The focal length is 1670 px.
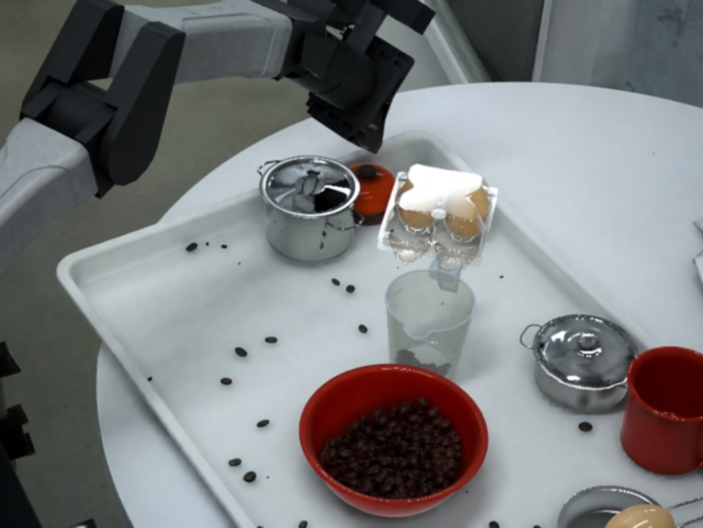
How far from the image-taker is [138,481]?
1458 mm

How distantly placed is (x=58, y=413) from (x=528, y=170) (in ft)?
3.207

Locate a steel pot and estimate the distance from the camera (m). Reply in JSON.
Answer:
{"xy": [308, 244], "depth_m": 1.647}

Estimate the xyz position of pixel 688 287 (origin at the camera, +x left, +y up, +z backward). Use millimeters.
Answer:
(-339, -23, -1678)

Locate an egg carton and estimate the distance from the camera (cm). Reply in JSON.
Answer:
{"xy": [415, 218], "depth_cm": 162.8}

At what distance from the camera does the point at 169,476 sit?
1.464 m

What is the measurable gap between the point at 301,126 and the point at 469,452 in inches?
20.96

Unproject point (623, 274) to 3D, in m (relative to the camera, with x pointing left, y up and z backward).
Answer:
(-0.276, -0.011, -1.688)

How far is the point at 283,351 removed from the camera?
1.578 meters

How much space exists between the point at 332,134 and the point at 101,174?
1.965 ft

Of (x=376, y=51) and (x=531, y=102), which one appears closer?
(x=376, y=51)

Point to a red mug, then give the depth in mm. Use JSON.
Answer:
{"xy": [661, 395], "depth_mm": 1524}

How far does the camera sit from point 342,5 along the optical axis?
1520 mm

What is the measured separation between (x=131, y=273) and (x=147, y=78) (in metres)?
0.432

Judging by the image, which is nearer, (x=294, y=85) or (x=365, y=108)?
(x=365, y=108)

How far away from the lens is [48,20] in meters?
3.251

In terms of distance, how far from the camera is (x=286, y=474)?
146.5 cm

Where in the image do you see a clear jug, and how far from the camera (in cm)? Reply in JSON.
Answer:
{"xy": [416, 321], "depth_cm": 158.1}

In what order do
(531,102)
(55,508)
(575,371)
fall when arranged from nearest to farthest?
(575,371)
(531,102)
(55,508)

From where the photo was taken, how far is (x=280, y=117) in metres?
3.054

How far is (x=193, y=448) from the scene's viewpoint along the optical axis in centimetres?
144.8
